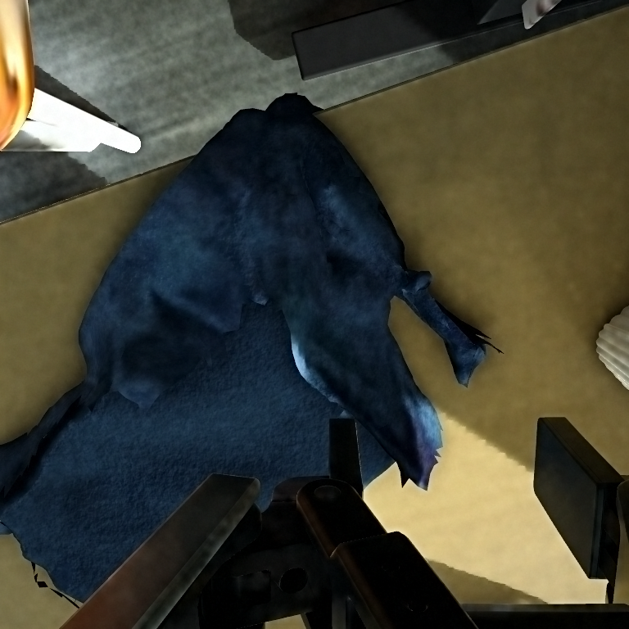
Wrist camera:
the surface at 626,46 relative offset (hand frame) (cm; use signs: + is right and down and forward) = 10.0, -12.5, 14.5
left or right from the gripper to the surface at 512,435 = right
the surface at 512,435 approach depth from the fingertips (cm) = 14.4
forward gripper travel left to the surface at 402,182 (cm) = 14.6
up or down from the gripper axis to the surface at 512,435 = down
